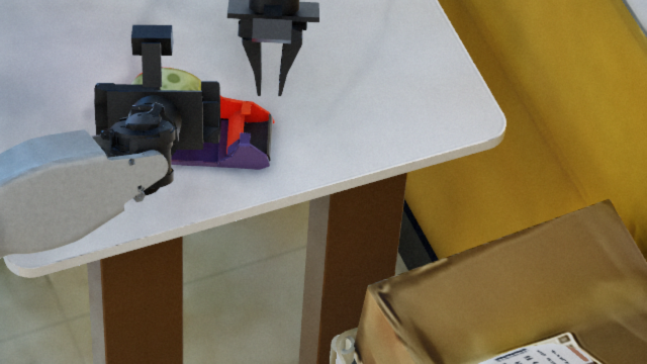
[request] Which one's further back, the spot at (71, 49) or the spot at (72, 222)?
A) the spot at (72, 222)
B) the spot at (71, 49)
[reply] B
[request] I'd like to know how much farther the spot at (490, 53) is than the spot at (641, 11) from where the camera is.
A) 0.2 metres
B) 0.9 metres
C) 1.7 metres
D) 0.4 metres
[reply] D
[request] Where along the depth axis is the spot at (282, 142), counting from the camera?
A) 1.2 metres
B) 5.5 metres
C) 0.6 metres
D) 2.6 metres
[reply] D
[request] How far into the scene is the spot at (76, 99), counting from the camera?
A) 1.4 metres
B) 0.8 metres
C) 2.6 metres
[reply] C
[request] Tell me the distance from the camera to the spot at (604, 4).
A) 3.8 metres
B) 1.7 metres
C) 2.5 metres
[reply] C
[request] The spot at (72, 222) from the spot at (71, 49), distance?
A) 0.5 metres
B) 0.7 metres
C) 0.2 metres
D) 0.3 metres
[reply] A
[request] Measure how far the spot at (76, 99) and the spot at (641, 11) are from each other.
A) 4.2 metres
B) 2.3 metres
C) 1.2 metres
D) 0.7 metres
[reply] D
